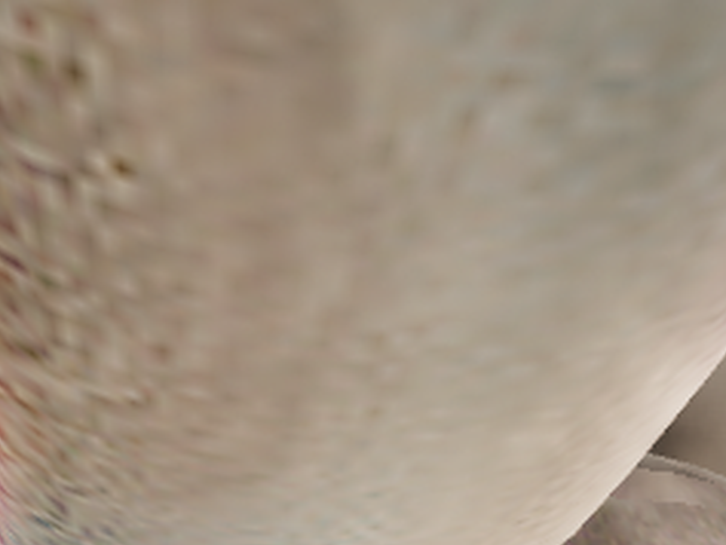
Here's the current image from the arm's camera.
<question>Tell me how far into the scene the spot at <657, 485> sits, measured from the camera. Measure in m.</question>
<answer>about 0.113 m</answer>
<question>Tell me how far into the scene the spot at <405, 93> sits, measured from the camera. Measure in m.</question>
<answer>about 0.026 m</answer>
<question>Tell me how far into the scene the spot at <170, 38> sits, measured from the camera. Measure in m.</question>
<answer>about 0.025 m</answer>
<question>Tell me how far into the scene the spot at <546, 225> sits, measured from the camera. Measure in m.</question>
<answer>about 0.031 m</answer>
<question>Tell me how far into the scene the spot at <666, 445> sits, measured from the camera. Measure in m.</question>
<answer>about 0.135 m</answer>
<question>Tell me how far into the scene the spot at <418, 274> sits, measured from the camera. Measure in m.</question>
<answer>about 0.033 m</answer>
